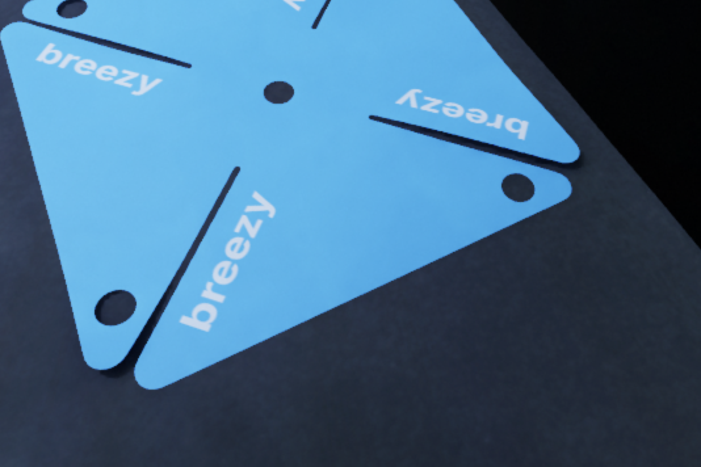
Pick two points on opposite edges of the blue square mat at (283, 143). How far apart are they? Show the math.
Actual size ≈ 21.1 cm
Endpoints: (46, 207), (519, 80)
Apparent size = √((519 - 46)² + (207 - 80)²) = 490 px
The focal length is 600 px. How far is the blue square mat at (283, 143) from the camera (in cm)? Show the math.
Distance from the camera = focal length × actual size / apparent size = 600 × 21.1 / 490 = 25.8 cm
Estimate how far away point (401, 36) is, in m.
0.30
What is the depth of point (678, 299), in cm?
23.1
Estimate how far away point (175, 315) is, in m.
0.22
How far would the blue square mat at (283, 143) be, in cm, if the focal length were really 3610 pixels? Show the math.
Distance from the camera = focal length × actual size / apparent size = 3610 × 21.1 / 490 = 155.5 cm
